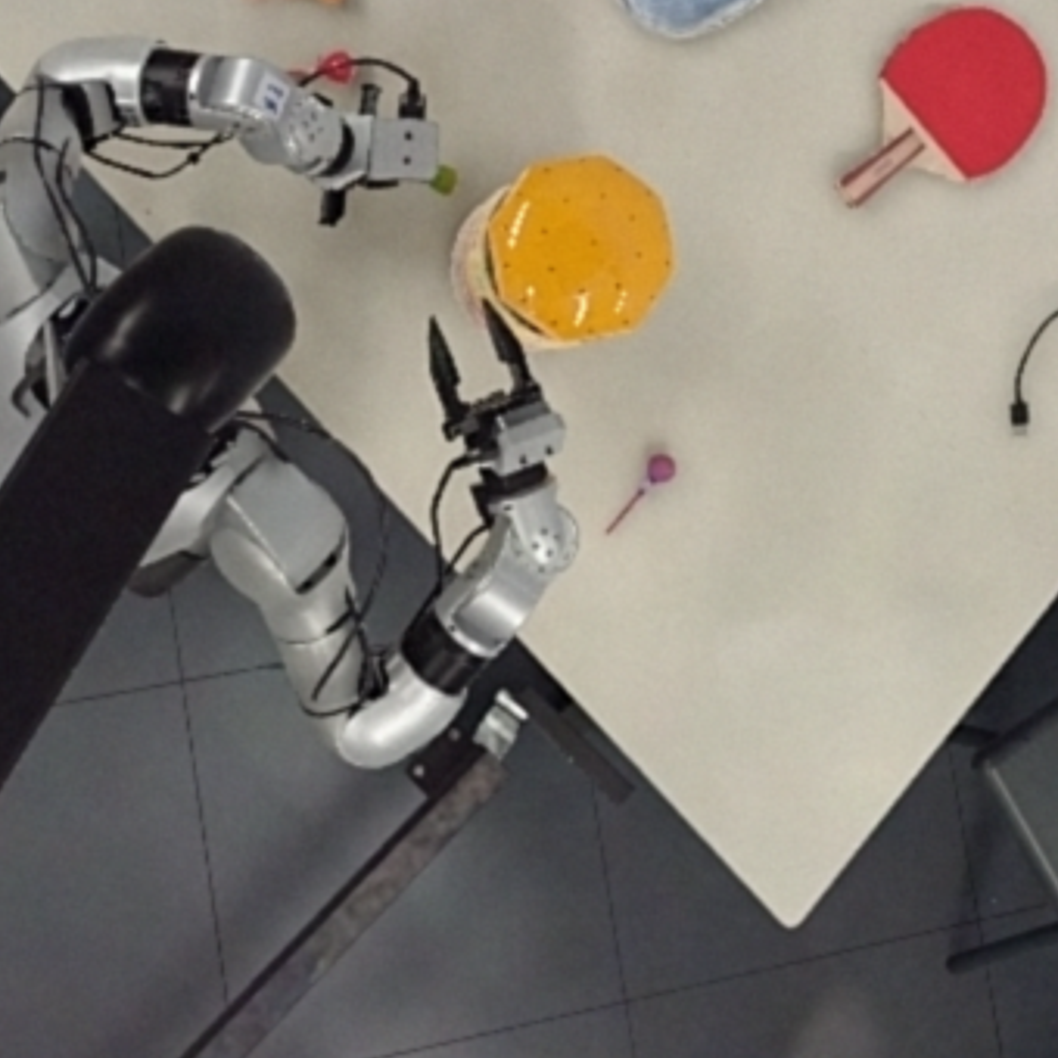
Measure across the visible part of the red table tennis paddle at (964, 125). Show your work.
True span: about 14.8 cm
Edges: (881, 91), (1020, 149)
Span in pixels = sqrt((1020 - 881)^2 + (149 - 91)^2) = 151 px
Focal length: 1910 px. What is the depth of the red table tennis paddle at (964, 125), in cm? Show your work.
Depth = focal length * true span / span in pixels = 1910 * 14.8 / 151 = 187.2 cm
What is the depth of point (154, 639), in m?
2.370
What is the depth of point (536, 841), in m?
2.441
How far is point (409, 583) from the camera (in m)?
2.444
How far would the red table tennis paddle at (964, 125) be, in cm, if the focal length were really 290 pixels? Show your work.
Depth = focal length * true span / span in pixels = 290 * 14.8 / 151 = 28.4 cm
